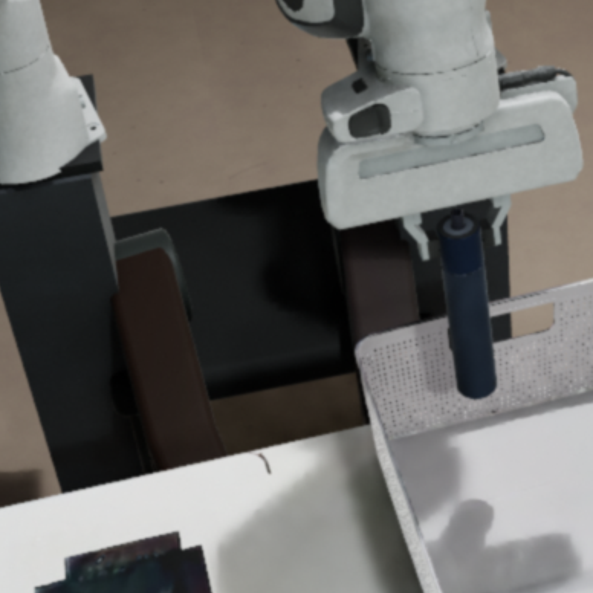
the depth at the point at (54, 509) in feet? 4.6 feet
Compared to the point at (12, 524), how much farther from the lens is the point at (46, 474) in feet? 3.7 feet
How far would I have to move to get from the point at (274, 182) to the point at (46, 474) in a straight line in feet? 2.8 feet
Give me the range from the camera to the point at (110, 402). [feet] 6.6 feet
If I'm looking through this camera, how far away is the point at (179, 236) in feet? 7.2 feet
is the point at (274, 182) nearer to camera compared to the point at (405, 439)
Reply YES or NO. NO
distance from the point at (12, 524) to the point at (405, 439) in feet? 1.2 feet
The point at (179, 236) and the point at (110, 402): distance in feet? 1.0 feet
